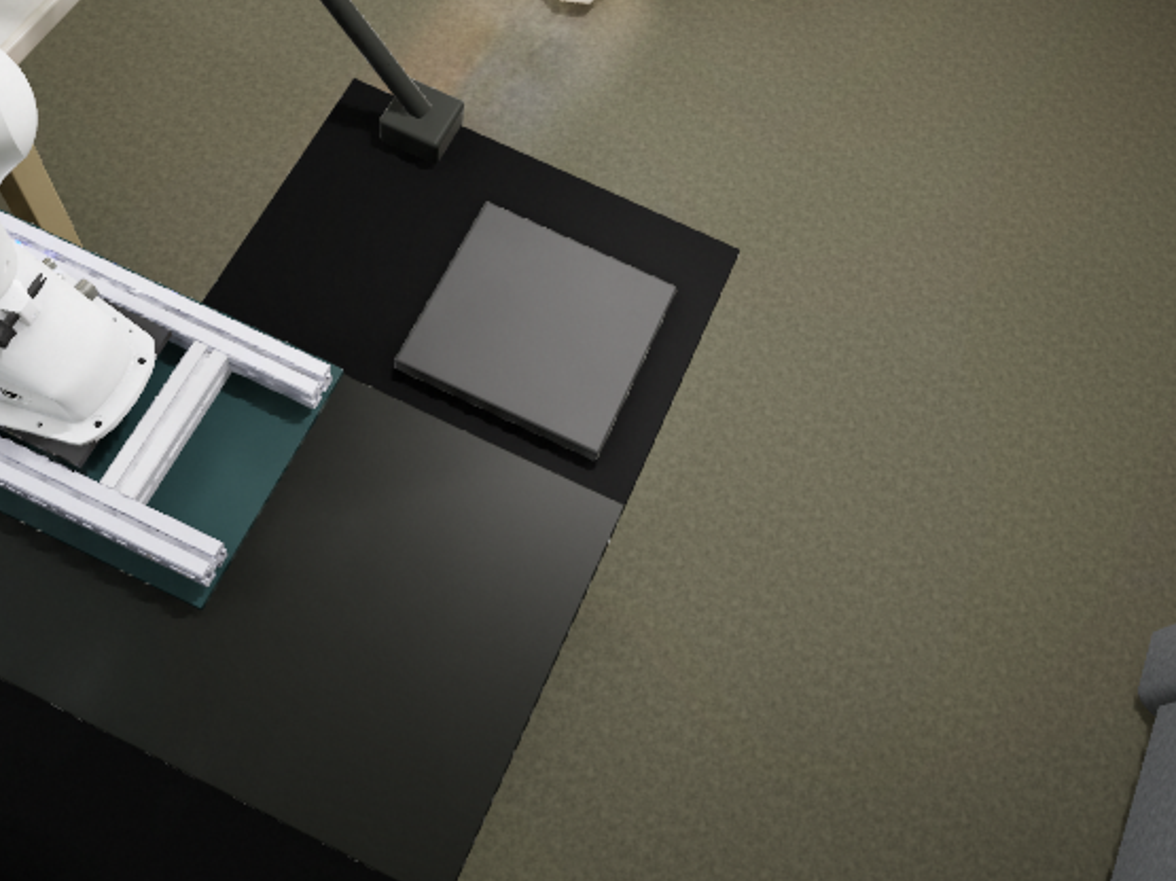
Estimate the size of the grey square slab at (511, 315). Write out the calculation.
Physical size ≈ 25.0 cm
Endpoints: (438, 282), (637, 374)
Size in pixels = √((637 - 438)² + (374 - 282)²) = 219 px
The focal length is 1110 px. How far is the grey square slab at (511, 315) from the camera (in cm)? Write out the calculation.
Distance = focal length · physical size / size in pixels = 1110 · 25.0 / 219 = 126.7 cm
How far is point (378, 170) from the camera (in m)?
1.348
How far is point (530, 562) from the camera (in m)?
1.180
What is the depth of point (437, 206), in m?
1.337
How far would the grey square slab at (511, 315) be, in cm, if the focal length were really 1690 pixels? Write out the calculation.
Distance = focal length · physical size / size in pixels = 1690 · 25.0 / 219 = 192.9 cm
